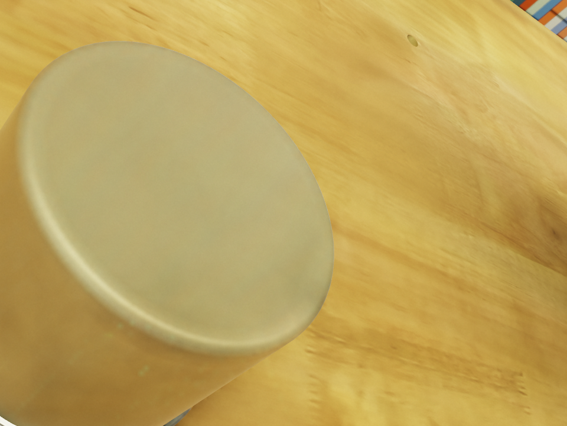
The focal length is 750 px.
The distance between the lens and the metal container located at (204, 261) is 17.4 centimetres.
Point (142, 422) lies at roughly 19.6 centimetres from the camera.
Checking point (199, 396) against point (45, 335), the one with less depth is point (45, 335).
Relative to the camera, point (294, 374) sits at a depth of 26.8 centimetres.
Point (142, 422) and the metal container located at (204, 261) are 5.2 centimetres apart.
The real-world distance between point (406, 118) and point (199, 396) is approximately 26.5 centimetres.
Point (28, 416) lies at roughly 19.0 centimetres from the camera.
